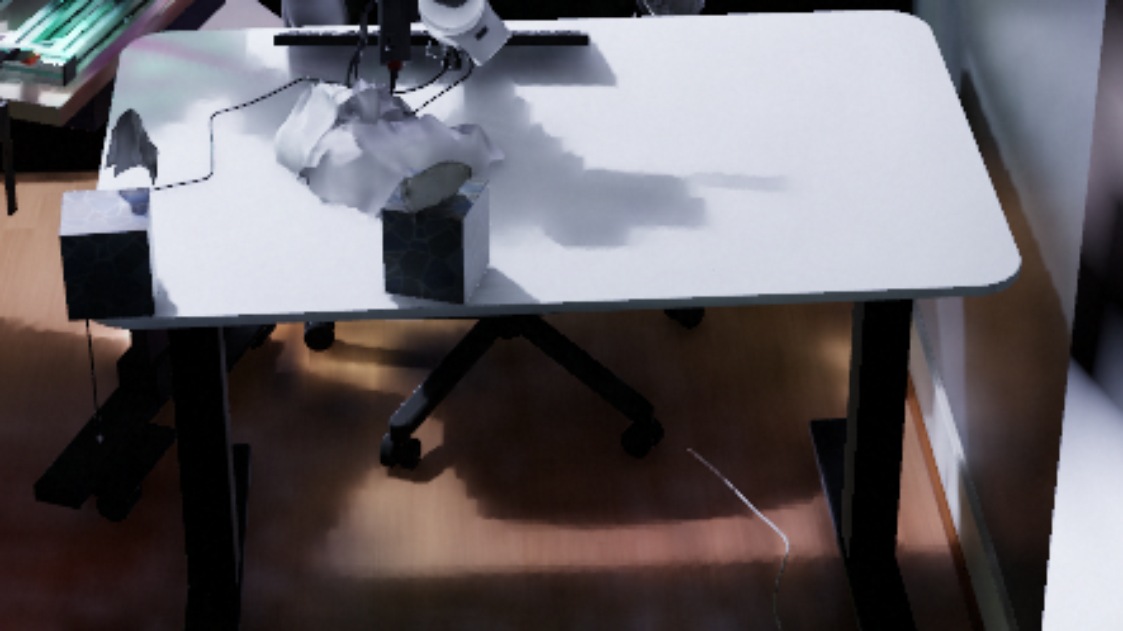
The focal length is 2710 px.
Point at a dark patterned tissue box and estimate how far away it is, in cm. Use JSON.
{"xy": [115, 236], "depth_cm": 326.7}
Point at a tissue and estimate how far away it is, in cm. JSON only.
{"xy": [130, 148], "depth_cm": 336.1}
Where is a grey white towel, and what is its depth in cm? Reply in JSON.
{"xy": [351, 150], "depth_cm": 355.9}
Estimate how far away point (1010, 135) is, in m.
3.755
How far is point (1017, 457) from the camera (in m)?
3.760
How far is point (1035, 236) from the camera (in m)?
3.610
